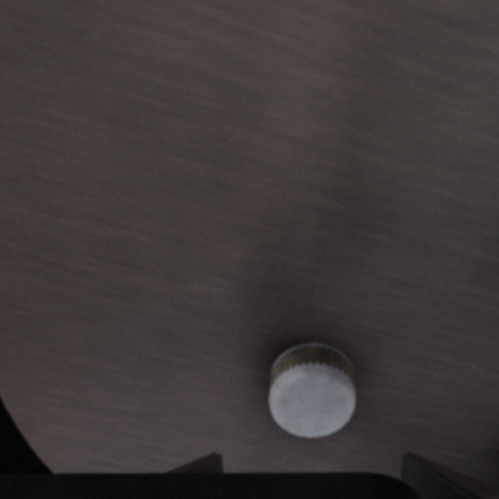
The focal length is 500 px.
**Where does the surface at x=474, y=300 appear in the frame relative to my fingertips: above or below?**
Above

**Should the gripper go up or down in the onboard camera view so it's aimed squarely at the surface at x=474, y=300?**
Up

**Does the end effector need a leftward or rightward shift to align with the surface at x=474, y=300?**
Right

